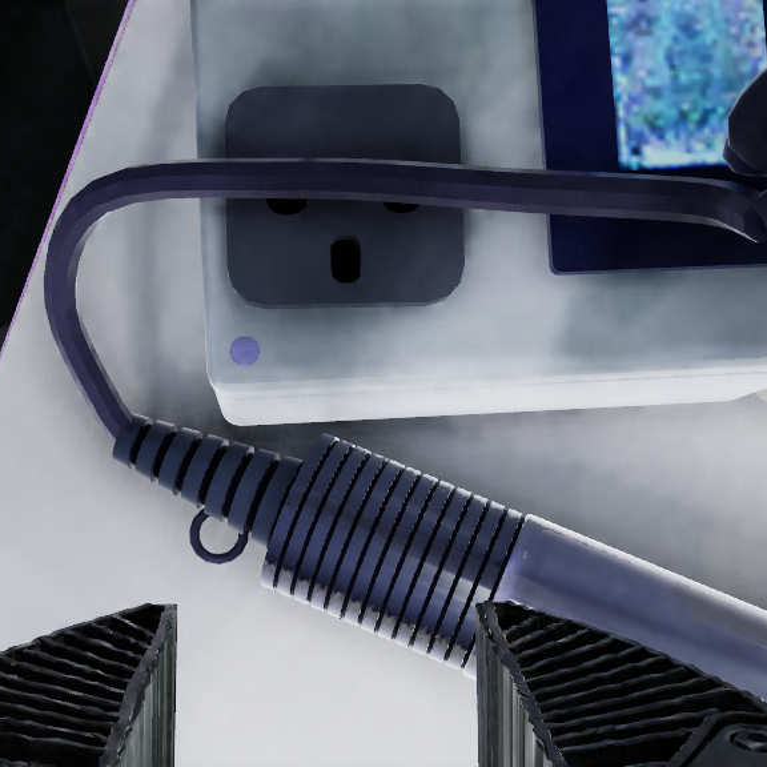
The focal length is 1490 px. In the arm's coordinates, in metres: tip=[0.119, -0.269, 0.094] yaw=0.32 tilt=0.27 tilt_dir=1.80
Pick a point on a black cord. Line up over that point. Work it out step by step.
Black cord: pixel (709, 208)
Where the gripper would land: (304, 645)
Error right in the image ≈ 0.053 m
Error up in the image ≈ 0.066 m
Image right, in the arm's axes = (cos(yaw), sin(yaw)) = (cos(0.32), sin(0.32)) = (0.949, 0.315)
Image up, in the arm's axes = (-sin(yaw), cos(yaw)) = (-0.315, 0.949)
Move = error right × image right + error up × image up = 0.053 × (0.949, 0.315) + 0.066 × (-0.315, 0.949) = (0.030, 0.079) m
Goal = tip + move = (0.119, -0.269) + (0.030, 0.079) = (0.149, -0.190) m
Length of the move = √(0.030² + 0.079²) = 0.085 m
Lined up before moving (within 0.02 m)? 0.085 ≥ 0.02, so no
